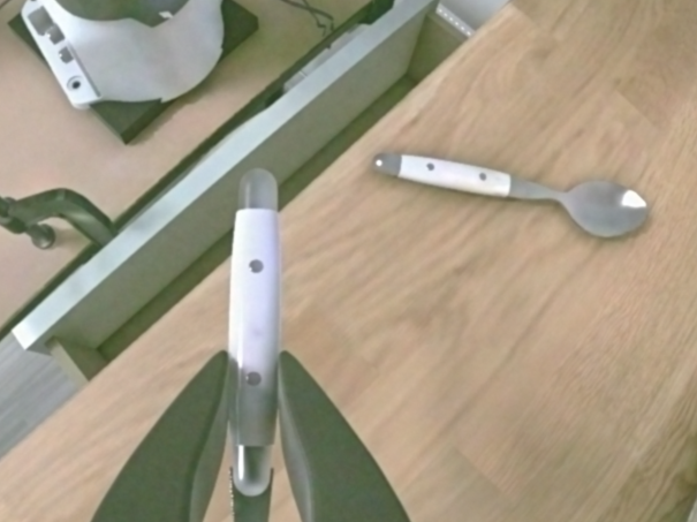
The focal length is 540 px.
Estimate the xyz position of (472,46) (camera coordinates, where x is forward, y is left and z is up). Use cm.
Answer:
(32.5, -8.4, 13.6)

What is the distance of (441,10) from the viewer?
43.67 inches

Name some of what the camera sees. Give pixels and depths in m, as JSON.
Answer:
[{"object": "spoon", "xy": [616, 218], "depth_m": 0.298}]

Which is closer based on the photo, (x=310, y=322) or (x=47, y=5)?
(x=310, y=322)

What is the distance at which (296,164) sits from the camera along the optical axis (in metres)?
0.490

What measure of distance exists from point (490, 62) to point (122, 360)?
0.281 meters

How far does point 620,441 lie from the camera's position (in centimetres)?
27.2

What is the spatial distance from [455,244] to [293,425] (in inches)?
7.47

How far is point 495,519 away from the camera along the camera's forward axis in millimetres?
255

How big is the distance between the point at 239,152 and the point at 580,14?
10.91 inches

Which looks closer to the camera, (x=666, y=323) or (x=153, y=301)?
(x=666, y=323)

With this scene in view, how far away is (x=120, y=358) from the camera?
0.253m

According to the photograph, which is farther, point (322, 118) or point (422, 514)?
point (322, 118)

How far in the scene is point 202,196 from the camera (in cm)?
37.5

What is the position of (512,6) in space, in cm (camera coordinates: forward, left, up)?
(34.0, -12.1, 17.4)

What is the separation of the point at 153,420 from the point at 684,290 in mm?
318

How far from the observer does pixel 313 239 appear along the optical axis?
281mm

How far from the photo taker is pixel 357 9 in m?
0.490
